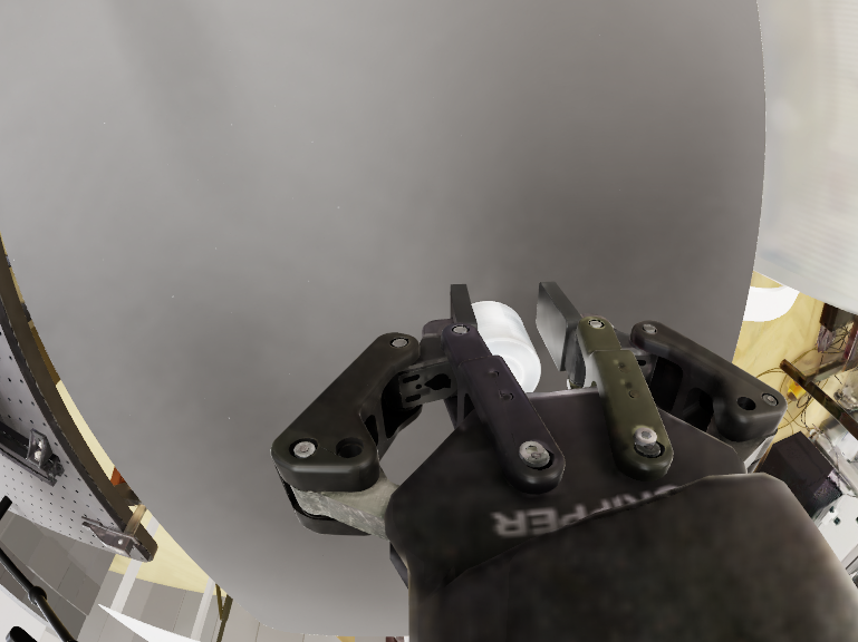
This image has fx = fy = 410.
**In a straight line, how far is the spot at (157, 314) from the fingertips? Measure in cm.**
The fingertips are 27.0 cm from the spot at (157, 314).

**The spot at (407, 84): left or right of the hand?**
Left!

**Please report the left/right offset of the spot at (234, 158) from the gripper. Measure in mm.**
Roughly 154 mm left for the spot at (234, 158).

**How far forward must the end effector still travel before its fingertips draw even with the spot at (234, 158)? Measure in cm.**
About 9.8 cm, forward only.

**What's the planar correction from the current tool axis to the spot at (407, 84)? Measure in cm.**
In the tool frame, pointing the fingers straight at the spot at (407, 84) calls for a shift of 4.1 cm left and 9.6 cm up.

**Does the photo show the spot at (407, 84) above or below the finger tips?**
The spot at (407, 84) appears above the finger tips in the photo.

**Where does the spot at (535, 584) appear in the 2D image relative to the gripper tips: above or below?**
In the 2D image, the spot at (535, 584) is below the gripper tips.

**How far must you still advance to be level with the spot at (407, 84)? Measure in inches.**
3.9 in ahead.

